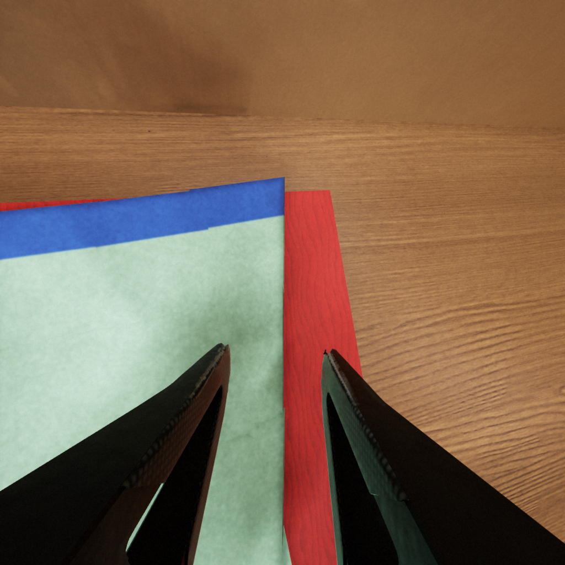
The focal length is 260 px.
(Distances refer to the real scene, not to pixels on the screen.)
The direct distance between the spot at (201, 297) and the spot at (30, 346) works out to 9 centimetres.
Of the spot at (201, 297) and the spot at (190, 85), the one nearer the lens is the spot at (201, 297).
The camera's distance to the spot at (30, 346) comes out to 14 centimetres.
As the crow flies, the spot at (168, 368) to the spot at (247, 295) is 6 centimetres.
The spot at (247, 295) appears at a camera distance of 17 centimetres.
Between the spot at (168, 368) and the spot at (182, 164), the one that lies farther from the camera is the spot at (182, 164).
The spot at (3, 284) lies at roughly 14 centimetres from the camera.
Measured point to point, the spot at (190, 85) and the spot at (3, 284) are 22 centimetres apart.
